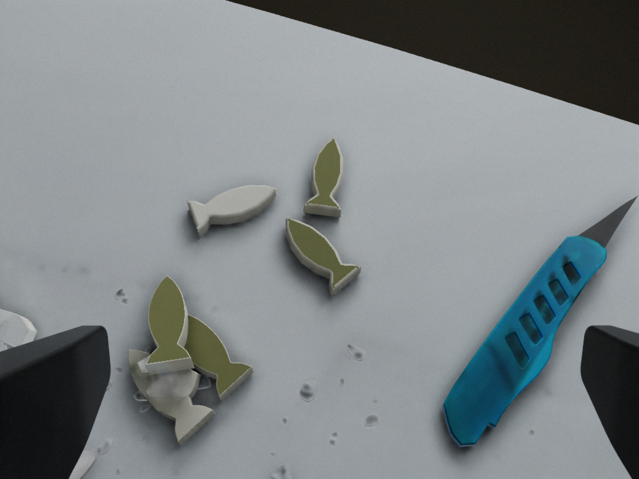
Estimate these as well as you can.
Relative to my fingers, the blue utility knife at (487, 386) is on my right.
In the gripper's forward direction, the gap from the tips to the point at (254, 265) measures 267 mm.
Relative to the gripper, the point at (206, 27) is on the left.
To center on the point at (375, 258), the arm must translate right.
Relative to the jaws, the side-to-side position of the point at (254, 265) is 45 mm to the left.
In the gripper's forward direction, the gap from the tips to the blue utility knife measures 211 mm.
